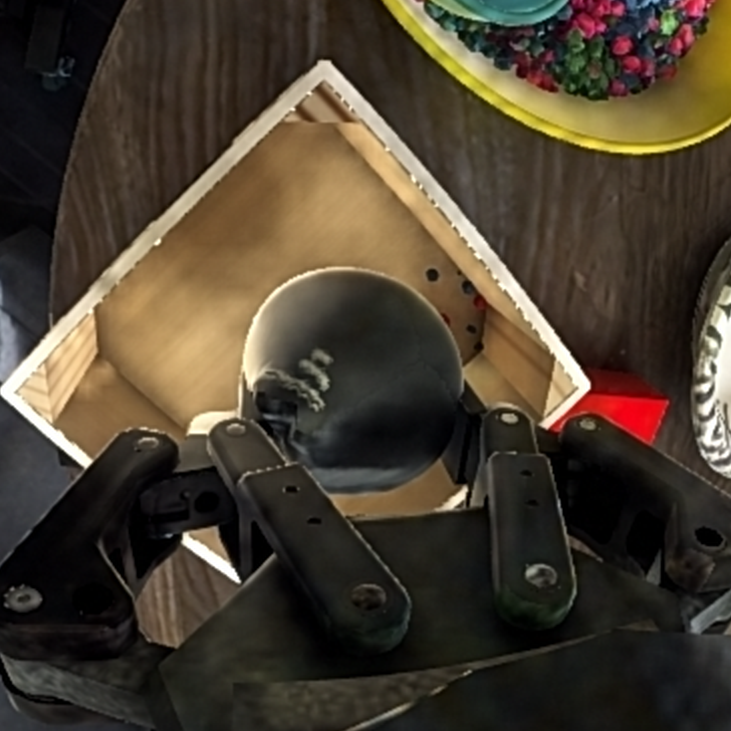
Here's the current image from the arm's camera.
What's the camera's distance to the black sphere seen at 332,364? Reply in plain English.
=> In camera coordinates, the black sphere seen at 332,364 has a depth of 5.2 inches.
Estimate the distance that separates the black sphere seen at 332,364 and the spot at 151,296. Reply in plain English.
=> The actual distance between the black sphere seen at 332,364 and the spot at 151,296 is close to 4.0 inches.
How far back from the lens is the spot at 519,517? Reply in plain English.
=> The range from the camera to the spot at 519,517 is 3.6 inches.
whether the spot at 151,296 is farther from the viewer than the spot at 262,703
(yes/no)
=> yes
